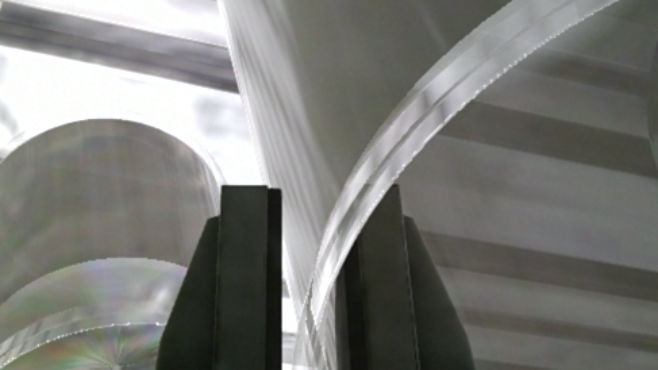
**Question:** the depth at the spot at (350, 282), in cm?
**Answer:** Approximately 12.2 centimetres.

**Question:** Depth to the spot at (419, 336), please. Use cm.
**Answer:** Approximately 11.8 centimetres.

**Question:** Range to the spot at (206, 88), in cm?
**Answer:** Approximately 28.7 centimetres.

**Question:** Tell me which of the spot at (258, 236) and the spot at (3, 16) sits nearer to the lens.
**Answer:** The spot at (258, 236).

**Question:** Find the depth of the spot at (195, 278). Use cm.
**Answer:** Approximately 12.4 centimetres.

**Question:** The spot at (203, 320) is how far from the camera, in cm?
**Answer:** Approximately 11.9 centimetres.

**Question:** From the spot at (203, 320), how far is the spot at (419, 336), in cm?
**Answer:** Approximately 2.1 centimetres.

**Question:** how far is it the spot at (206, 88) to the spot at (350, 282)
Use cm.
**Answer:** Approximately 17.1 centimetres.

